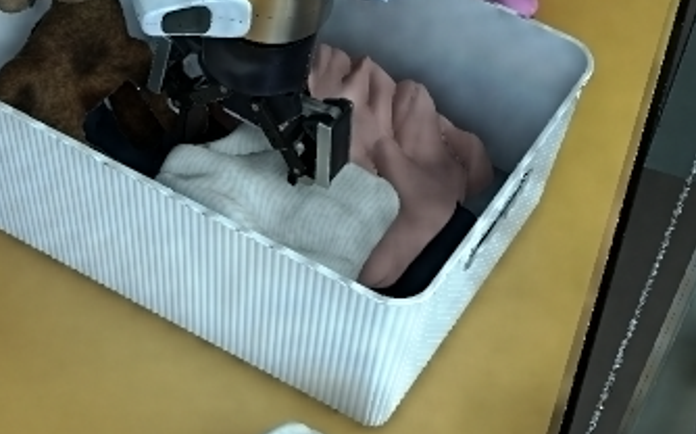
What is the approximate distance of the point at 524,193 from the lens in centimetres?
108.3

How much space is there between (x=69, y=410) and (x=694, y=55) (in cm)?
126.5

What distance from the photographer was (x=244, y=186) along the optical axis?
1020 millimetres

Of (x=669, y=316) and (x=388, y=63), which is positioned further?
(x=388, y=63)

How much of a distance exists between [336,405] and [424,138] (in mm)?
228

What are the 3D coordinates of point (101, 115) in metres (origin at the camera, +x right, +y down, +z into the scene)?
(-0.192, -0.079, 1.149)

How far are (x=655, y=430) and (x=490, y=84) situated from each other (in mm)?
315

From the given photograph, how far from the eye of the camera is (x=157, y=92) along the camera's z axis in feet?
3.46

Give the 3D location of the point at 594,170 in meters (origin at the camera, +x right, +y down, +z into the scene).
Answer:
(0.204, -0.039, 1.220)

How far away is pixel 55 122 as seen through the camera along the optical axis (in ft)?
3.35

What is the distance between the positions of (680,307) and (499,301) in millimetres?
240

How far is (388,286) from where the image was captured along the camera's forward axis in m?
1.08

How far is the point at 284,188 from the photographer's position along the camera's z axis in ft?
3.42

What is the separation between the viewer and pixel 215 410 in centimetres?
104.0

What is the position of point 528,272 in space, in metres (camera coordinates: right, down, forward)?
(0.140, 0.043, 1.144)

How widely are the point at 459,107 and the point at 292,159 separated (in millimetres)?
209

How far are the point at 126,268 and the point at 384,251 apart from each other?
188 millimetres

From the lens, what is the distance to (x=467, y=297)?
1.09 m

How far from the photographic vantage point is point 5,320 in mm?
1075
